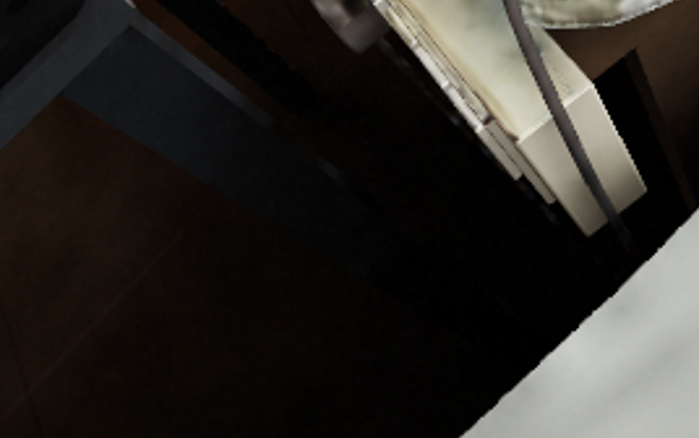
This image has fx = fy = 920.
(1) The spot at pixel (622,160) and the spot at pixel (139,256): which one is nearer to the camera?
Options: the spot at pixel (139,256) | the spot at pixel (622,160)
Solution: the spot at pixel (622,160)
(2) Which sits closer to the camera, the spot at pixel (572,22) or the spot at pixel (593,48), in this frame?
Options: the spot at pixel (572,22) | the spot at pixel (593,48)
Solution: the spot at pixel (572,22)
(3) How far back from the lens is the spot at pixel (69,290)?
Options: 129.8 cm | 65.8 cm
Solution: 129.8 cm
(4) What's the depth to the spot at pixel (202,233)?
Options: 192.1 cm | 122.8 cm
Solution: 122.8 cm
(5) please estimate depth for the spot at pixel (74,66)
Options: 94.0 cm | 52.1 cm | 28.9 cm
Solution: 28.9 cm
